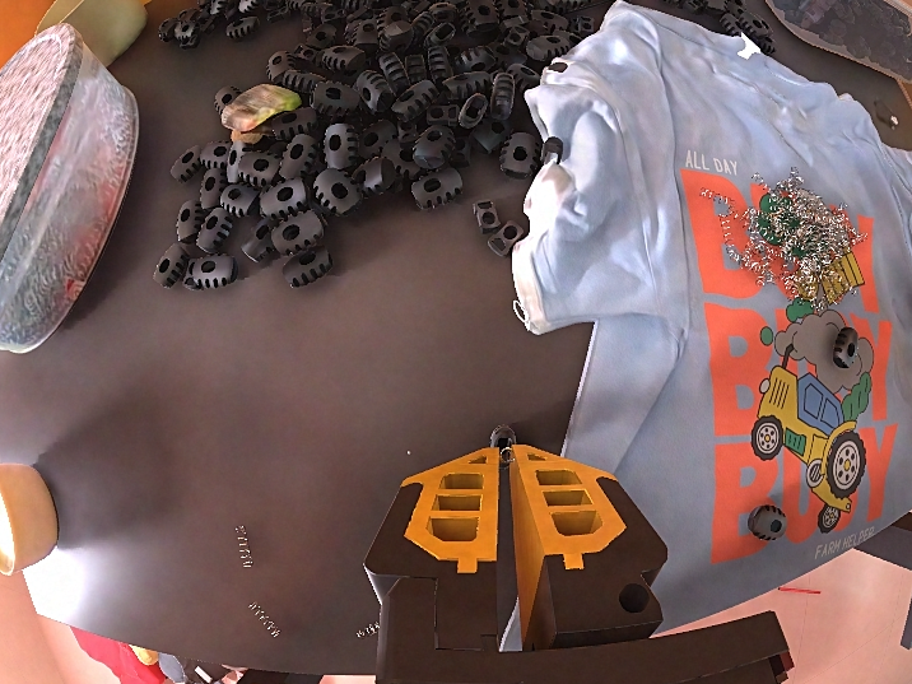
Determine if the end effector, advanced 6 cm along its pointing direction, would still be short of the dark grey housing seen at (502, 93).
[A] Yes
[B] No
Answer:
[A]
